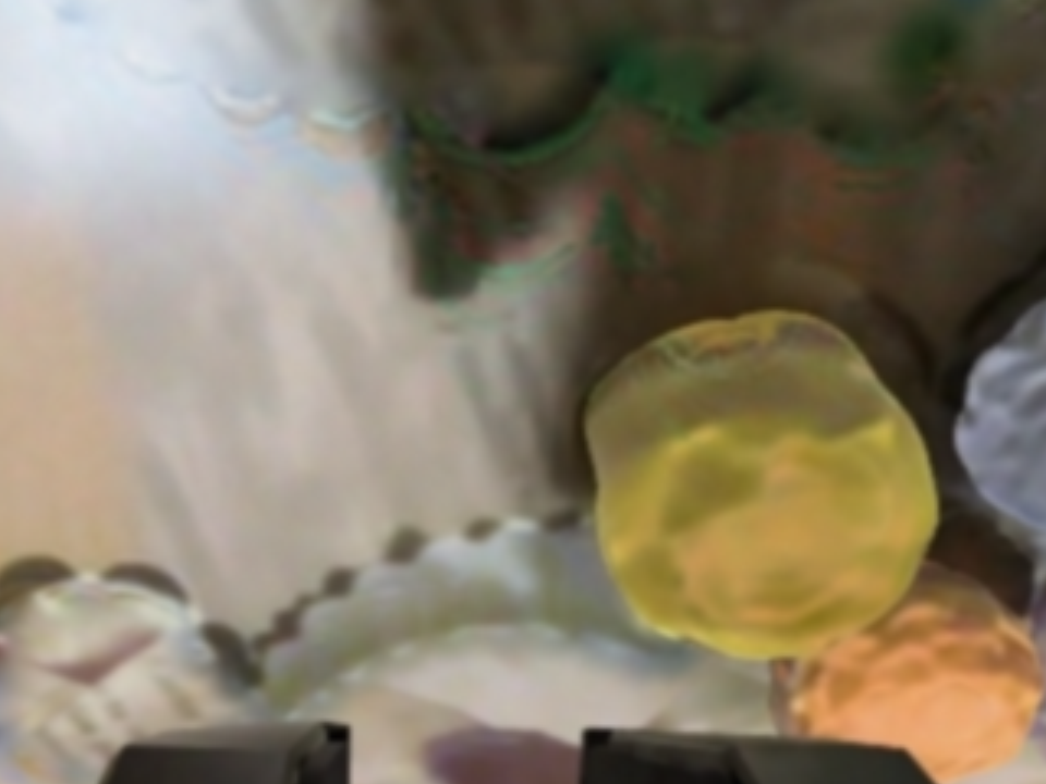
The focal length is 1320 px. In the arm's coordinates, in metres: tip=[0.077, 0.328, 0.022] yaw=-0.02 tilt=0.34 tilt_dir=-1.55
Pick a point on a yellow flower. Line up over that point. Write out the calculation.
Yellow flower: pixel (691, 449)
Spot straight below the gripper: (421, 393)
Gap right in the image ~ 0.021 m
Gap up in the image ~ 0.002 m
Image right, in the arm's axes = (cos(yaw), sin(yaw)) = (cos(-0.02), sin(-0.02)) = (1.000, -0.020)
Image up, in the arm's axes = (-sin(yaw), cos(yaw)) = (0.020, 1.000)
Move = gap right * image right + gap up * image up = 0.021 * (1.000, -0.020) + 0.002 * (0.020, 1.000) = (0.021, 0.002) m
Goal = tip + move = (0.077, 0.328) + (0.021, 0.002) = (0.098, 0.330) m
Length of the move = sqrt(0.021**2 + 0.002**2) = 0.021 m
Lined up already (within 0.02 m)? 0.021 >= 0.02, so no
